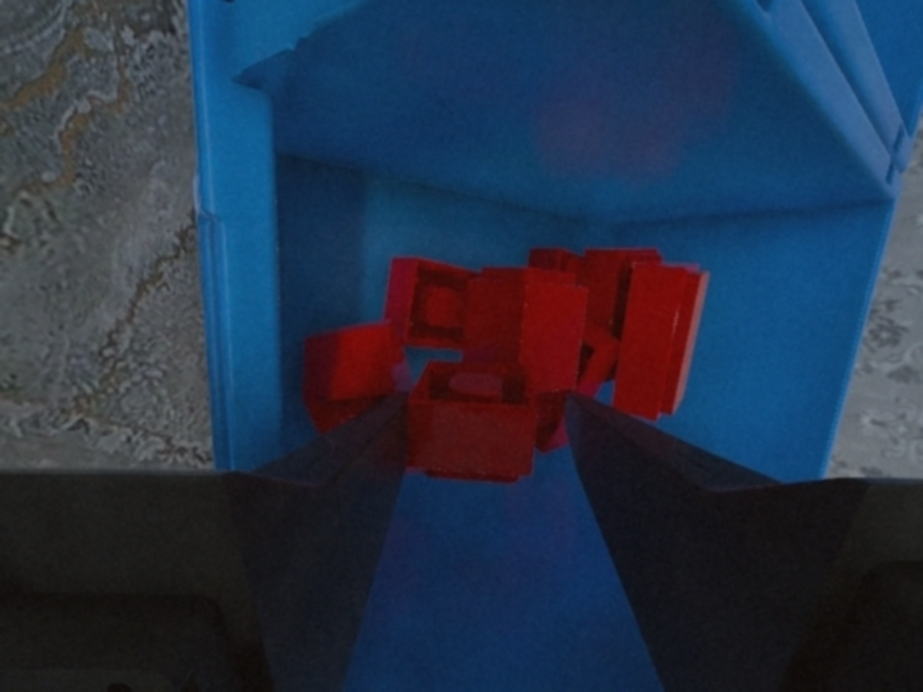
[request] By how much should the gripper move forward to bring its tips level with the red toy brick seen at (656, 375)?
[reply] The axial distance from the jaws to the red toy brick seen at (656, 375) is 0.043 m.
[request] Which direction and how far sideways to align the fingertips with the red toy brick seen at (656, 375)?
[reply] With respect to the gripper tips, the lateral displacement of the red toy brick seen at (656, 375) is 0.071 m to the right.
